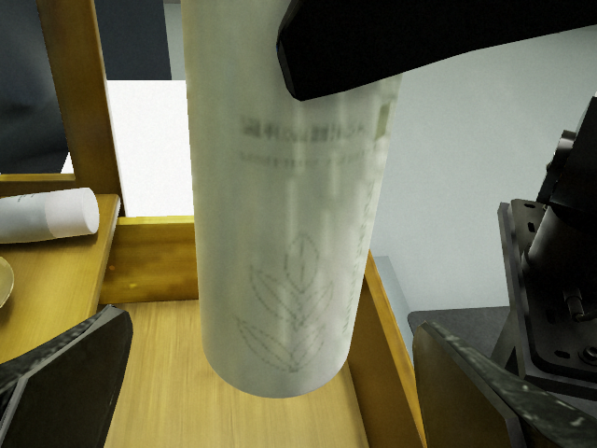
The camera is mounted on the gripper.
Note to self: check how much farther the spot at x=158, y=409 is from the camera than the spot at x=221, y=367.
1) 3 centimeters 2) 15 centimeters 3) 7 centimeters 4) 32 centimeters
4
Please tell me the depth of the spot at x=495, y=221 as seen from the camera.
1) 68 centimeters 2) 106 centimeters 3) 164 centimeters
3
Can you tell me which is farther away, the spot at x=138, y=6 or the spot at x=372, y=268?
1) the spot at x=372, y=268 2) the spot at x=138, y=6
2
